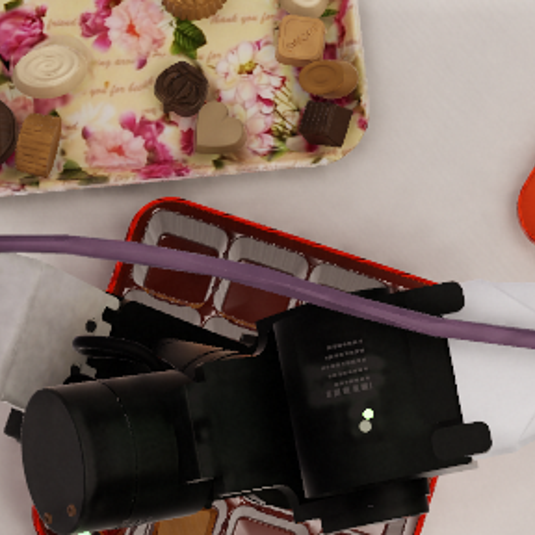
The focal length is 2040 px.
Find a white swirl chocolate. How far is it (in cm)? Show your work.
Position in the image: (64, 75)
Edge pixels: (13, 72), (87, 72)
Size in the image = 87 - 13 = 74 px
Actual size: about 3.8 cm
Depth = focal length * actual size / size in the image = 2040 * 3.8 / 74 = 104.8 cm
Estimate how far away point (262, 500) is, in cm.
79.5
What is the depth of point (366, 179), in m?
1.086
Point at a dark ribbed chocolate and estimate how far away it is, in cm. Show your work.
Position in the image: (327, 119)
Edge pixels: (302, 118), (347, 131)
Size in the image = sqrt((347 - 302)^2 + (131 - 118)^2) = 47 px
Actual size: about 2.4 cm
Depth = focal length * actual size / size in the image = 2040 * 2.4 / 47 = 104.2 cm
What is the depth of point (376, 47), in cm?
109.7
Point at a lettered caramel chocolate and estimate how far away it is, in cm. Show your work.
Position in the image: (292, 45)
Edge pixels: (297, 66), (303, 16)
Size in the image = sqrt((303 - 297)^2 + (66 - 16)^2) = 50 px
Actual size: about 2.6 cm
Depth = focal length * actual size / size in the image = 2040 * 2.6 / 50 = 106.1 cm
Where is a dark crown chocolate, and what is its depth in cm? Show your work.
Position in the image: (182, 93)
Edge pixels: (169, 67), (194, 112)
Size in the image = sqrt((194 - 169)^2 + (112 - 67)^2) = 51 px
Actual size: about 2.7 cm
Depth = focal length * actual size / size in the image = 2040 * 2.7 / 51 = 108.0 cm
